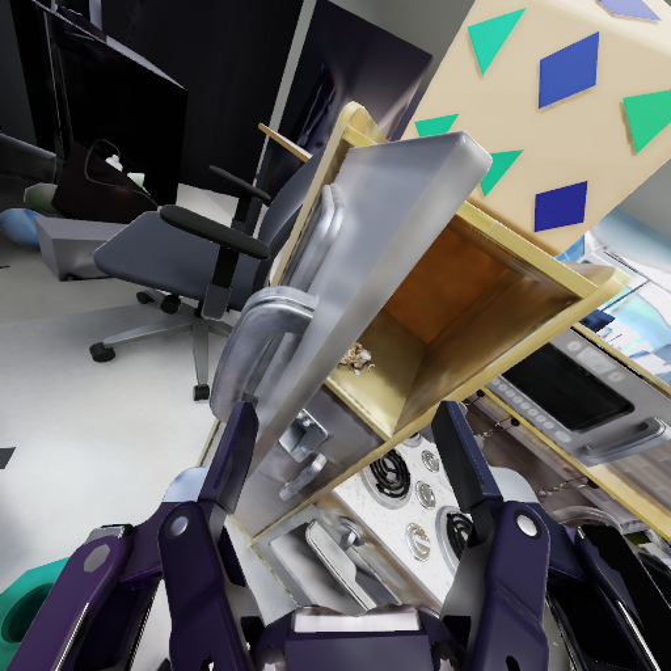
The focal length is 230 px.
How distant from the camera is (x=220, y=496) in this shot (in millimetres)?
74

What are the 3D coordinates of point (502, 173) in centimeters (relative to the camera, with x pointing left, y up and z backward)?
(-13.8, 13.4, -18.7)

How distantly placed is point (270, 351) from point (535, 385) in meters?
0.490

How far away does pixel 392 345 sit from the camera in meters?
0.512

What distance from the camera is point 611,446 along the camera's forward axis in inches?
14.36

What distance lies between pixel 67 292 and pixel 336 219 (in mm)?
1475

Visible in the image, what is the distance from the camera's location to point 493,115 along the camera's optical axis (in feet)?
0.590

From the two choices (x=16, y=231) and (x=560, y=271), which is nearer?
(x=560, y=271)

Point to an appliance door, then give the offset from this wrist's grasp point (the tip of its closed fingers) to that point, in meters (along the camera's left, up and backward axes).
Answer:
[292, 317], offset (0.023, 0.036, 0.021)

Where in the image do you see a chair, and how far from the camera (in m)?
[193,271], 0.760 m

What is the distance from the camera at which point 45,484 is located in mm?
604

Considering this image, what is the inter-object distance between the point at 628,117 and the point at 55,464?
3.968 feet

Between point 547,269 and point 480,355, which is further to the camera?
point 480,355

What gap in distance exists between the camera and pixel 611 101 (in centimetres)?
15.1

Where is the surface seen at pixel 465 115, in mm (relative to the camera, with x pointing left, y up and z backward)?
(-108, 182, -187)

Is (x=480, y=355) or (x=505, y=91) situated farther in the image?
(x=480, y=355)

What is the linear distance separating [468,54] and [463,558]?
1.040 feet

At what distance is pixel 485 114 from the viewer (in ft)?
0.596

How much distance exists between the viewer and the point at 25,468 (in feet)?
1.989
